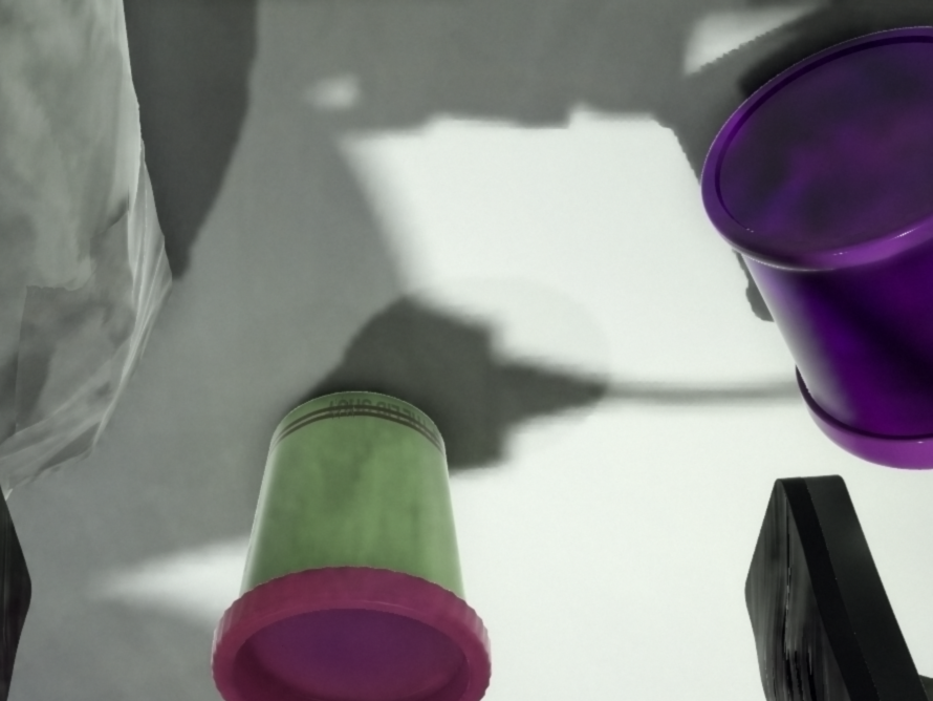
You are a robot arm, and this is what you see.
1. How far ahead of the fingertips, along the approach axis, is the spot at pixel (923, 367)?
It's 3.4 cm.
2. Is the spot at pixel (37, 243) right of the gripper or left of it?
For the spot at pixel (37, 243), it's left.
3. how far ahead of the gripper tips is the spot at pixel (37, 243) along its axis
Approximately 2.2 cm.
